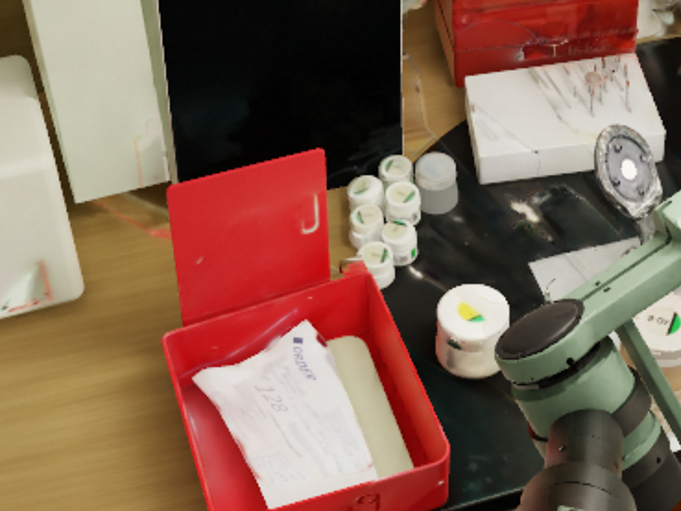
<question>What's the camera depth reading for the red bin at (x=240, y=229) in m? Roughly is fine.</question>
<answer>1.5 metres.</answer>
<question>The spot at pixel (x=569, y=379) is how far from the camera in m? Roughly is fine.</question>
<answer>1.2 metres.</answer>
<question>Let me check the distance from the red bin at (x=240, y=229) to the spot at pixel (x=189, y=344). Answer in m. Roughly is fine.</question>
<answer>0.1 metres.</answer>
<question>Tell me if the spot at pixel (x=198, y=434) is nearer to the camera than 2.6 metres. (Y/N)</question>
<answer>Y.</answer>
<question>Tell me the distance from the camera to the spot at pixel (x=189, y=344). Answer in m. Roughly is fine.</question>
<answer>1.6 metres.</answer>
